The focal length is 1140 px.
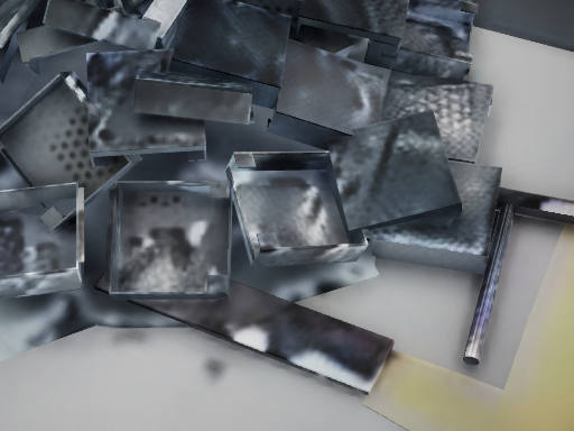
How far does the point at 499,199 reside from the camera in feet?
1.40

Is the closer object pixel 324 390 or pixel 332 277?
pixel 324 390

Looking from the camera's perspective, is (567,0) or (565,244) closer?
(565,244)

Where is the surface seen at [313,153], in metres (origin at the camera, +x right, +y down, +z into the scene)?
(0.010, -0.023, 0.429)

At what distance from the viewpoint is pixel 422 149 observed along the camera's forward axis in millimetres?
426

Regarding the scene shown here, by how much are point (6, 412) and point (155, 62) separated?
0.14 metres

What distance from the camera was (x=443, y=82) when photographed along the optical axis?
46.1 cm

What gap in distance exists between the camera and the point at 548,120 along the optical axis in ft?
1.51

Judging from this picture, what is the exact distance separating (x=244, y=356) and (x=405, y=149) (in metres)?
0.10

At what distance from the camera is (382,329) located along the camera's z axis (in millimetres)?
405

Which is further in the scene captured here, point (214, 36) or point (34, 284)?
point (214, 36)

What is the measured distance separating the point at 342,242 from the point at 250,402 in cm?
7.2

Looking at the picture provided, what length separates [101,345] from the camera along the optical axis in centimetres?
40.9

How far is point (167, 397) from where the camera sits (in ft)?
1.29

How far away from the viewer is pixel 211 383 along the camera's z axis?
396 mm

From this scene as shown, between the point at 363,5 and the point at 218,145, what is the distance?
0.269 ft

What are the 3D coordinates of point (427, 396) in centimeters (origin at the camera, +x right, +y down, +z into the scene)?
(4.8, 6.1, 38.6)
